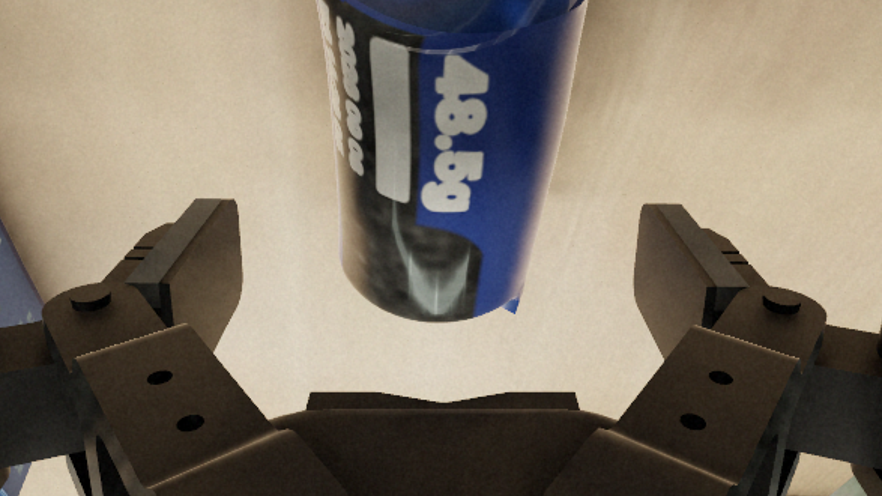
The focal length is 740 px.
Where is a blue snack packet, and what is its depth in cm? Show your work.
Position in the image: (412, 239)
Opposite edges: (326, 60), (567, 106)
Apparent size = √((567 − 326)² + (106 − 60)²) = 245 px
True size ≈ 4.3 cm
Depth = focal length × true size / apparent size = 740 × 4.3 / 245 = 13.0 cm
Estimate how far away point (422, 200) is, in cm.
13.4
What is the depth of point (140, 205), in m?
0.201
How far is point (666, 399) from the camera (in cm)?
7.6
